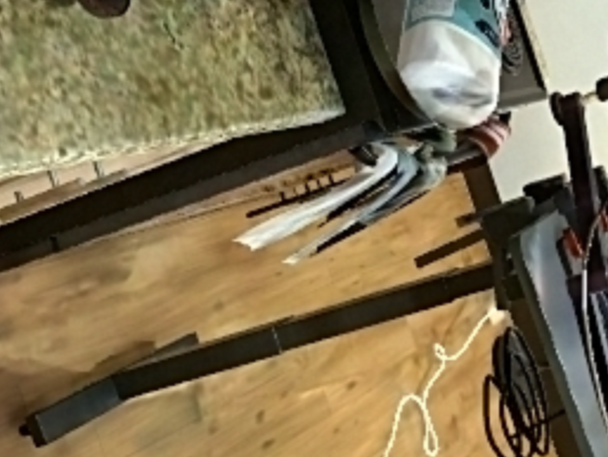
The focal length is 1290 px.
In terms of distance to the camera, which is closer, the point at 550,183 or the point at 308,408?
the point at 550,183

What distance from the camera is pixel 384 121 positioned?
185.7 cm

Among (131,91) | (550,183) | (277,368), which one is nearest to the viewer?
(131,91)

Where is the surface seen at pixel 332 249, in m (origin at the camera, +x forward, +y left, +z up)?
(3.506, -0.078, -0.057)

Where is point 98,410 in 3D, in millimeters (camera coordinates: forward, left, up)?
(2411, 369, -331)

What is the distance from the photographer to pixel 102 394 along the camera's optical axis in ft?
7.989

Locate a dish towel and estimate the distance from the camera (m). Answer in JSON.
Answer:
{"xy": [374, 174], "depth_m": 1.963}

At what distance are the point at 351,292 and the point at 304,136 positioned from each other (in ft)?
5.375

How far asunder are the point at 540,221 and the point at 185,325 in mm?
1154

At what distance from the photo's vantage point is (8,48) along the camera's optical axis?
1.299 metres

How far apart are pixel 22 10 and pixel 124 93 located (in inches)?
5.94

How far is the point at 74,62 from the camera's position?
1.379 m

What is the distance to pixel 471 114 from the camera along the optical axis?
1.854 meters

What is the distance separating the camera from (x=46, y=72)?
1.336 meters

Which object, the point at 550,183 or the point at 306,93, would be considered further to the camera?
the point at 550,183

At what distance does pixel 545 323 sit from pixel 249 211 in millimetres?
1483

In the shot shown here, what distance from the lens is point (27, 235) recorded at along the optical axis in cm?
219.0

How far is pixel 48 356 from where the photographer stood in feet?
8.145
